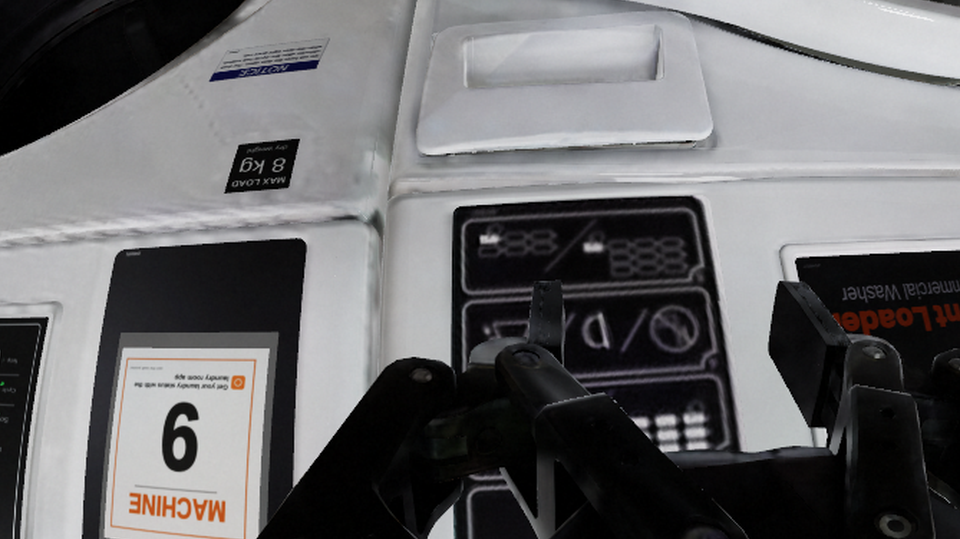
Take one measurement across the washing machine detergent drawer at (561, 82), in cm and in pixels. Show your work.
Physical size: about 13.7 cm
Edges: (423, 90), (701, 74)
Size in the image = sqrt((701 - 423)^2 + (90 - 74)^2) = 278 px
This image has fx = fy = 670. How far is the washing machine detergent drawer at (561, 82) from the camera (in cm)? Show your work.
Depth = focal length * physical size / size in the image = 670 * 13.7 / 278 = 33.0 cm
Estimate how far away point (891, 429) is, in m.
0.09
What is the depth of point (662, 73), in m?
0.32
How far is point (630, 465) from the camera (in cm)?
8.7
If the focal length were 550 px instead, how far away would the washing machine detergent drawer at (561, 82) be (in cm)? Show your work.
Depth = focal length * physical size / size in the image = 550 * 13.7 / 278 = 27.1 cm
